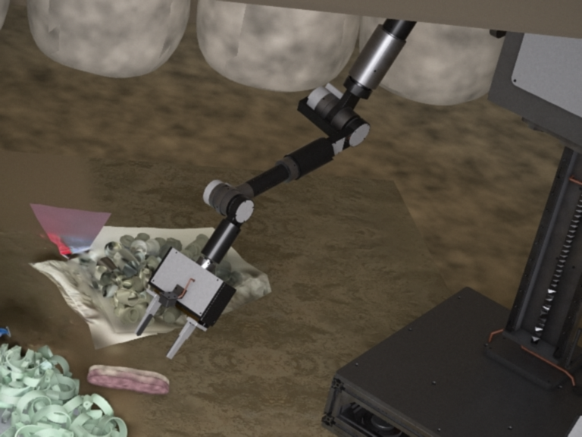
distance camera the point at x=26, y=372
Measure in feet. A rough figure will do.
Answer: Approximately 12 ft.
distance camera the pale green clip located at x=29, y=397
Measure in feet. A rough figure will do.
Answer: Approximately 12 ft.
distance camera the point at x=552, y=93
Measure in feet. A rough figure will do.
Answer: Approximately 10 ft.
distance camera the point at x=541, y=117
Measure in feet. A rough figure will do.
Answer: Approximately 10 ft.
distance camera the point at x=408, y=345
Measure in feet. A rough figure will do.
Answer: Approximately 12 ft.
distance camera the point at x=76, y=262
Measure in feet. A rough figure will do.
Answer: Approximately 14 ft.
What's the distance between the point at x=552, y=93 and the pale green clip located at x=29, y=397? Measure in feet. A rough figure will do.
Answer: Approximately 4 ft.
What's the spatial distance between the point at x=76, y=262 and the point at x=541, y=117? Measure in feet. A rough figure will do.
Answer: Approximately 5 ft.
